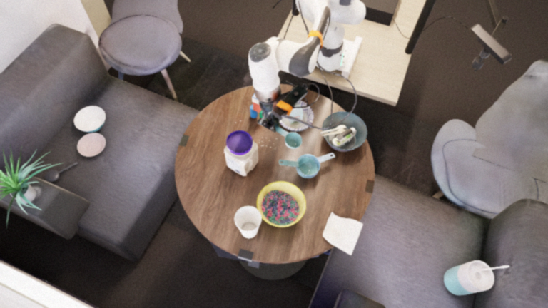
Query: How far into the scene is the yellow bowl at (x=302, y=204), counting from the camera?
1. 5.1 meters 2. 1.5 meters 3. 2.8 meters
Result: 2.
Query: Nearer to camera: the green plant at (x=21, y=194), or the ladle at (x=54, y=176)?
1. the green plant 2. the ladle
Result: 1.
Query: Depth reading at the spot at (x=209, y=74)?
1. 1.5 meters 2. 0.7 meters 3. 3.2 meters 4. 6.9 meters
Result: 3.
